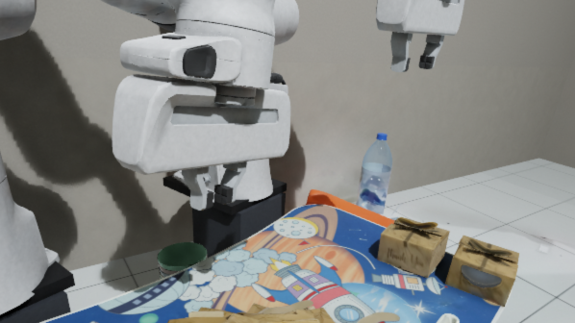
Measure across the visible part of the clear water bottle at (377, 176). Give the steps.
True size ≈ 9.0 cm
Edge pixels: (360, 173), (389, 178)
Size in pixels = √((389 - 360)² + (178 - 173)²) = 29 px
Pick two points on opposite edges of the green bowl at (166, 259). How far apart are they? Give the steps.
True size ≈ 7.7 cm
Edge pixels: (159, 263), (205, 248)
Size in pixels = √((205 - 159)² + (263 - 248)²) = 48 px
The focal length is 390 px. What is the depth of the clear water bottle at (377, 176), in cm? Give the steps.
Depth = focal length × true size / size in pixels = 390 × 9.0 / 29 = 121.0 cm
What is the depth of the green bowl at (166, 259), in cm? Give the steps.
Depth = focal length × true size / size in pixels = 390 × 7.7 / 48 = 62.6 cm
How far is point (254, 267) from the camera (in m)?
0.58
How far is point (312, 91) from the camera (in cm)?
117.3
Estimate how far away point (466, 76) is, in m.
1.58
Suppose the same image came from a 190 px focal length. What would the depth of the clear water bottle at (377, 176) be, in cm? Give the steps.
Depth = focal length × true size / size in pixels = 190 × 9.0 / 29 = 59.0 cm
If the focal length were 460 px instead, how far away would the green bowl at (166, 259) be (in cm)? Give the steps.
Depth = focal length × true size / size in pixels = 460 × 7.7 / 48 = 73.8 cm
